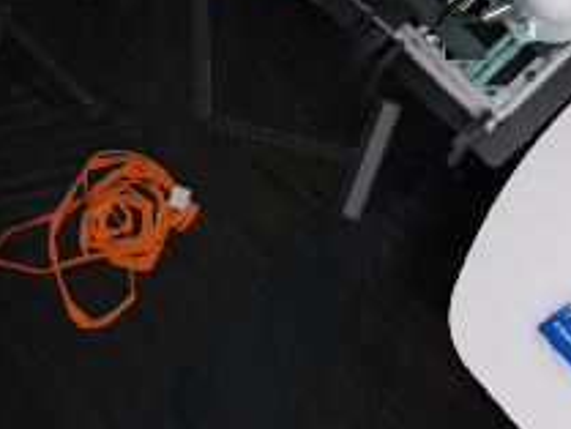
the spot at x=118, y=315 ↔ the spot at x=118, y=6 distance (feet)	2.9
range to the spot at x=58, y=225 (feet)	9.7
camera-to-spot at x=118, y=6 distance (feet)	9.8
